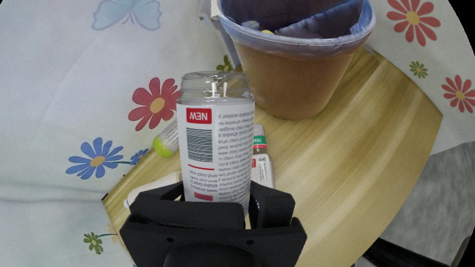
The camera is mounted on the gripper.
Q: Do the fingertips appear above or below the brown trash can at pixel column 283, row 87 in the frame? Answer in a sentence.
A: The fingertips appear below the brown trash can at pixel column 283, row 87 in the frame.
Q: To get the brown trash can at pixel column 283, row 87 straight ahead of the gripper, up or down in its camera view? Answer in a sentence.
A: Head up to aim at the brown trash can at pixel column 283, row 87.
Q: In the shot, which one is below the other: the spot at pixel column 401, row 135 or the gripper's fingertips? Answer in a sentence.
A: The gripper's fingertips appear below the spot at pixel column 401, row 135 in the shot.
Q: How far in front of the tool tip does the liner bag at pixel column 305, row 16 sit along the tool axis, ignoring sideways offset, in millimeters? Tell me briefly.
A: Roughly 235 millimeters.
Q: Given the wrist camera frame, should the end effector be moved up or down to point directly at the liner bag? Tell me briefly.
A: Looks like up.
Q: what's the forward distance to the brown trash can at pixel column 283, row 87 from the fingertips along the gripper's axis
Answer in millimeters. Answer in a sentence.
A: The brown trash can at pixel column 283, row 87 is 132 millimeters ahead.
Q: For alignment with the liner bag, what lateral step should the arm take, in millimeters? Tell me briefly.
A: Estimate: 192 millimeters to the right.
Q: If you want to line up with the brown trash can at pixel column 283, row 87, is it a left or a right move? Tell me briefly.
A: I'm going with right.
